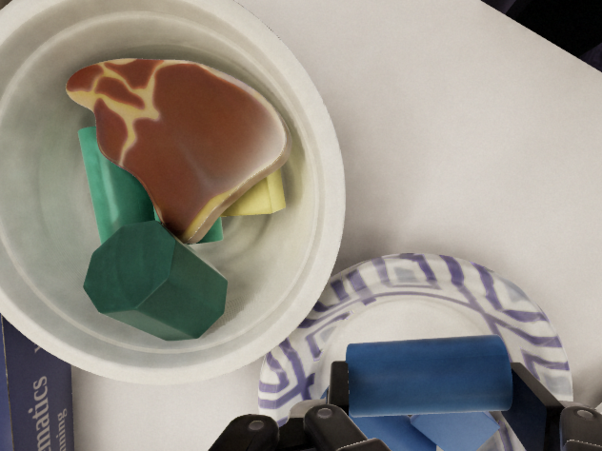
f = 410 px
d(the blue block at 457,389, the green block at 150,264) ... 122 mm
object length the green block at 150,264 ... 54 mm
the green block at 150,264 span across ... 38 mm
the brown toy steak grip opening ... 71 mm
